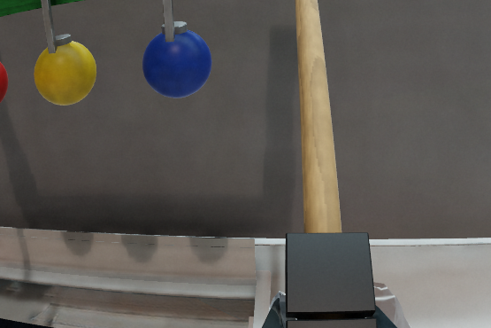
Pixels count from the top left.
> How far ahead of the fingertips, in the direction they point, is the compartment lid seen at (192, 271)? In cm, please. No need to be exact. Say it as you would aloud.
twenty-six centimetres
> How far ahead of the fingertips, in the direction they point, is the blue bauble seen at (167, 55)? In cm, please. No need to be exact. Say it as you would aloud.
twelve centimetres
> How far ahead of the fingertips, in the direction they point, is the yellow bauble seen at (70, 79)? In cm, please. No need to be exact. Say it as you would aloud.
twelve centimetres
> For the blue bauble seen at (167, 55), give the up-or-down offset from the gripper's boresight in the wrist image. In cm, please. No need to be exact. Say it as you would aloud.
four centimetres up
> Estimate the left/right move needed to align the gripper with the blue bauble seen at (167, 55). In cm, please. No need to be exact. Say it as you would aloud.
six centimetres left
> Determine the left-right offset of the compartment lid from the fingertips. In cm, please. No need to be exact. Say it as you would aloud.
ten centimetres left
